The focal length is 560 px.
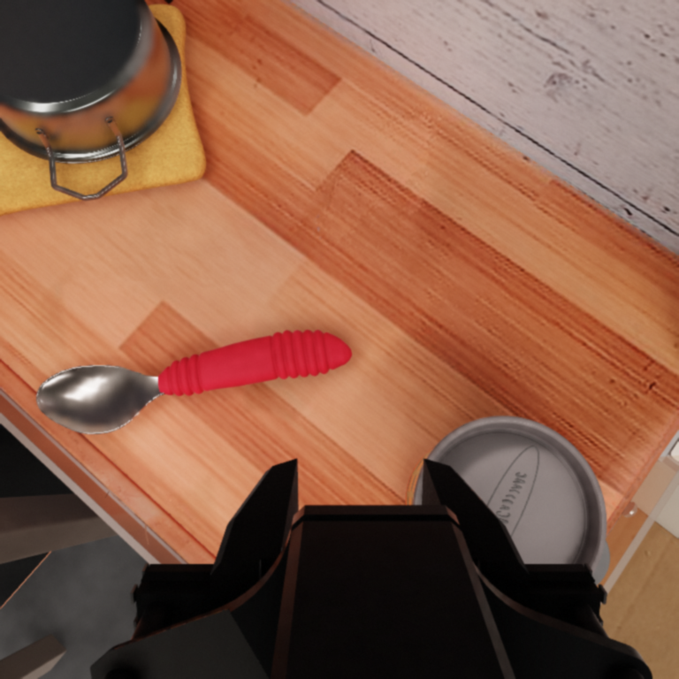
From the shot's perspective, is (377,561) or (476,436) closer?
(377,561)

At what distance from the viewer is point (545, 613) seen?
0.397ft

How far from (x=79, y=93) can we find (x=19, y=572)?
0.90m

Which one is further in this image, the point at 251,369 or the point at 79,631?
the point at 79,631

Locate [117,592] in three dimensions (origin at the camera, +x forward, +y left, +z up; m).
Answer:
(0.933, 0.371, -0.423)

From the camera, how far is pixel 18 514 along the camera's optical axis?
47.5cm

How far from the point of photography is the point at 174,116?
289 mm

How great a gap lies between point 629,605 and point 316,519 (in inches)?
13.21

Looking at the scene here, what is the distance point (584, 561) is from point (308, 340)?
13.8 centimetres

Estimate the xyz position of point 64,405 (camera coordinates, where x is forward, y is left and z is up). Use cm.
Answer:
(26.1, 12.8, -3.1)

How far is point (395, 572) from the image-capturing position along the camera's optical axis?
80 millimetres

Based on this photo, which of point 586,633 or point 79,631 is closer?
point 586,633

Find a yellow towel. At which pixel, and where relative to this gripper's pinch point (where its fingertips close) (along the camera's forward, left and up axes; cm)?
[178, 156], offset (11.5, 8.8, 14.0)

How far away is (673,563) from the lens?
1.145 feet

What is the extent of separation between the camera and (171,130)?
0.942 feet

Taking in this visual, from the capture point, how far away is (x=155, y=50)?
0.881 feet

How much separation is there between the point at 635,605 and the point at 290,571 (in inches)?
13.68

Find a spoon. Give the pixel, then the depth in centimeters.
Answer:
[99, 393], 26.4 centimeters

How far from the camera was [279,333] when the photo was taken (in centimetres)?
25.8
